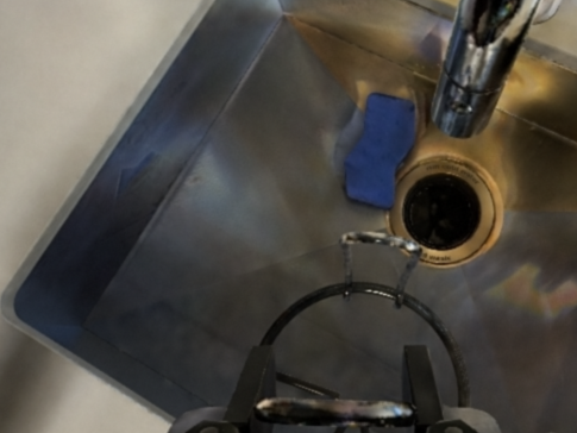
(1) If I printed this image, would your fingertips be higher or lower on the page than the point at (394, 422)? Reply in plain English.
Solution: In the image, the fingertips appear higher than the point at (394, 422).
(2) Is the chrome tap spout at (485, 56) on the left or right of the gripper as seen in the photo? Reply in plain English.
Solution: Easy: right.
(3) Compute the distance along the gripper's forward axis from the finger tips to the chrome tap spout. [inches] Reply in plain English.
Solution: 2.8 in more.
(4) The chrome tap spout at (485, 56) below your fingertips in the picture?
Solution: No.
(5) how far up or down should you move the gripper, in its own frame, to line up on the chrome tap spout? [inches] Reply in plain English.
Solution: That's 3.4 in up, gripper frame.
